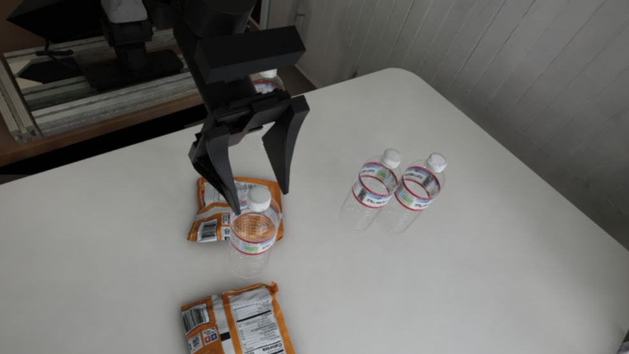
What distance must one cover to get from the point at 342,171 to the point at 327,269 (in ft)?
0.734

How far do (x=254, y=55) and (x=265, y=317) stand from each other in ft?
1.150

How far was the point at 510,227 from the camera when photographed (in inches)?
28.23

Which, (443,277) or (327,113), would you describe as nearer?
(443,277)

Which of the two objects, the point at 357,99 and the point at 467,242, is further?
the point at 357,99

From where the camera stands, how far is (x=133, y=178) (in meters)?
0.595

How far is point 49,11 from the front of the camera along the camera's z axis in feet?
2.377

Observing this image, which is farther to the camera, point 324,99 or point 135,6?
point 324,99

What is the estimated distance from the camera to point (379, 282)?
1.885 feet

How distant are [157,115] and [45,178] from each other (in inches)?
10.66

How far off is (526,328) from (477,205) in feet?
0.829

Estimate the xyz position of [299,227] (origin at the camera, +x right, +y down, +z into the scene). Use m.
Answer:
(-0.028, 0.091, 0.606)

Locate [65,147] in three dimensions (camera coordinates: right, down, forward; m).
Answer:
(-0.516, -0.062, 0.696)

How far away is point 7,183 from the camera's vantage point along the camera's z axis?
54.0 cm

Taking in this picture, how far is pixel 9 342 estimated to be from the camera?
0.419m

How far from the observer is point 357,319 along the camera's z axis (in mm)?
528

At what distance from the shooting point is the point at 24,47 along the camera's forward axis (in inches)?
30.92

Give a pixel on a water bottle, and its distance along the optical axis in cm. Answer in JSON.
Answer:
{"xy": [247, 233], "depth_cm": 40.6}
